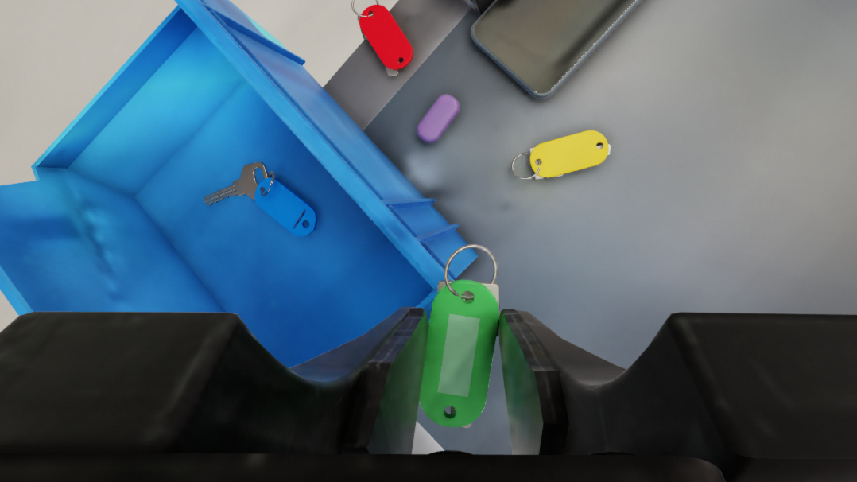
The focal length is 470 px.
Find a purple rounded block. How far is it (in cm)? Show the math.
Position in the image: (429, 129)
Endpoints: (422, 139), (454, 97)
Size in the image = √((454 − 422)² + (139 − 97)²) = 53 px
True size ≈ 3.4 cm
Distance from the camera = focal length × true size / size in the image = 470 × 3.4 / 53 = 30.2 cm
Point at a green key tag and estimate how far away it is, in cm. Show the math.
Position in the image: (465, 380)
Endpoints: (427, 330), (495, 340)
Size in the image = √((495 − 427)² + (340 − 330)²) = 69 px
True size ≈ 2.2 cm
Distance from the camera = focal length × true size / size in the image = 470 × 2.2 / 69 = 15.0 cm
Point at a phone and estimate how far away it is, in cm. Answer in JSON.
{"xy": [544, 13], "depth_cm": 28.9}
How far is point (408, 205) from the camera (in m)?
0.245
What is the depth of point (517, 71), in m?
0.290
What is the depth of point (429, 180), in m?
0.306
